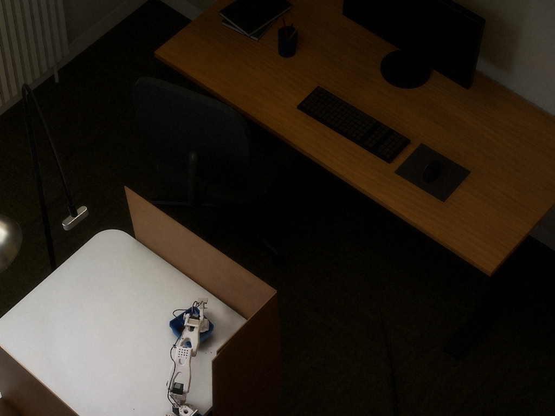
What's the depth of the cardboard wall @ x=178, y=252 in this frame?
[A] 1.80 metres
[B] 4.75 metres
[C] 2.92 metres
B

Now find how far the surface at x=169, y=71 is from the cardboard wall @ x=178, y=252.
[A] 1.00 metres
[B] 0.48 metres
[C] 0.23 metres
A

Quick one: the surface at x=232, y=183 nearer the lens than the surface at x=236, y=377?
[A] Yes
[B] No
B

Depth of the surface at x=213, y=31 from the viewer?
[A] 5.56 metres
[B] 12.08 metres
A

Could you estimate how far the surface at x=169, y=71 is from the camera?
[A] 2.59 metres
[B] 5.47 metres
[C] 1.22 metres
B

